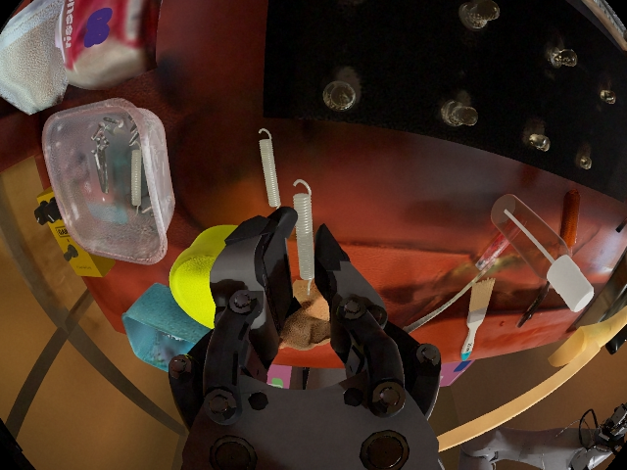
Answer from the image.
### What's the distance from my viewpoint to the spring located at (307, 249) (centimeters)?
about 12.8 cm

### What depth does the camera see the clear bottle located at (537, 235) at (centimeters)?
about 12.7 cm

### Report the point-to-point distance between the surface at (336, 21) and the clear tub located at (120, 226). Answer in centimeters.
about 22.2 cm

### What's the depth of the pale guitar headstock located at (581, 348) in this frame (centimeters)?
about 13.2 cm

